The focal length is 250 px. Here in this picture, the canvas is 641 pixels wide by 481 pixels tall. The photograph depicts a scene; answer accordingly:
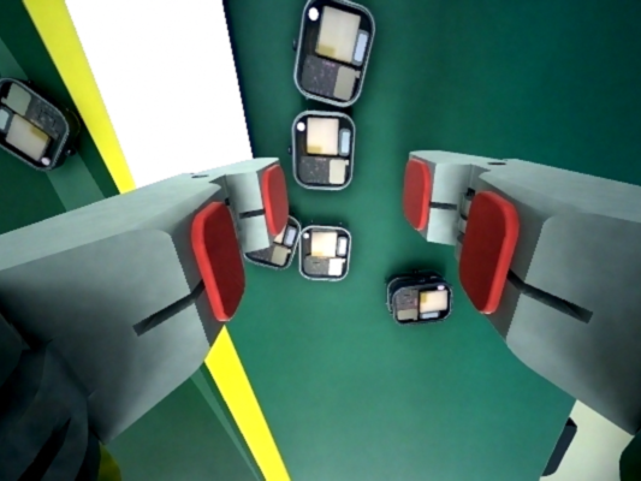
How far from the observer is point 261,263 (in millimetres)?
188

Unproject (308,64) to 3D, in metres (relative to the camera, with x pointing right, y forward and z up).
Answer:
(-0.005, 0.135, 0.093)

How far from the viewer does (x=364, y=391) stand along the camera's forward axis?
265 mm

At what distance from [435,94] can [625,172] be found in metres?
0.142

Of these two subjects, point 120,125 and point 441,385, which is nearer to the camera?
point 120,125

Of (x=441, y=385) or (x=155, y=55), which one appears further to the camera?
(x=441, y=385)

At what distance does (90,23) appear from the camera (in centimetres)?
14.0

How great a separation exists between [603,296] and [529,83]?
0.158 metres

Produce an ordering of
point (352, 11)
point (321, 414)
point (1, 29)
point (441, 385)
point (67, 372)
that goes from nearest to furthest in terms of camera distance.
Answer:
point (67, 372) < point (352, 11) < point (1, 29) < point (441, 385) < point (321, 414)

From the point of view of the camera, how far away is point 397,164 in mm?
162

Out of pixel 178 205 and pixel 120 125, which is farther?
pixel 120 125

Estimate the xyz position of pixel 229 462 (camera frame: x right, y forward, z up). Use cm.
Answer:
(-11.7, 34.3, -29.2)

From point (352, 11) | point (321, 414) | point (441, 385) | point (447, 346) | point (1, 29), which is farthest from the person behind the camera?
point (321, 414)

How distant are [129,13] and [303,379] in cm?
29.6

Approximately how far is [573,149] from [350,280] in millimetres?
172

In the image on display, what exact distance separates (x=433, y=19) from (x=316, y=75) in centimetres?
6.7

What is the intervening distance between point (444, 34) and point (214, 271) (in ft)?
0.539

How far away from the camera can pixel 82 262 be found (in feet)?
0.138

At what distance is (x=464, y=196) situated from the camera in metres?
0.091

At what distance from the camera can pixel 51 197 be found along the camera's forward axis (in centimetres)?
19.0

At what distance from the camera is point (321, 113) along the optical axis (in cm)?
14.2

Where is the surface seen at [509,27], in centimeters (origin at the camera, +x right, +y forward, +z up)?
(10.1, 12.8, 11.3)

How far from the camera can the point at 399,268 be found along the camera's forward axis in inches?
7.74
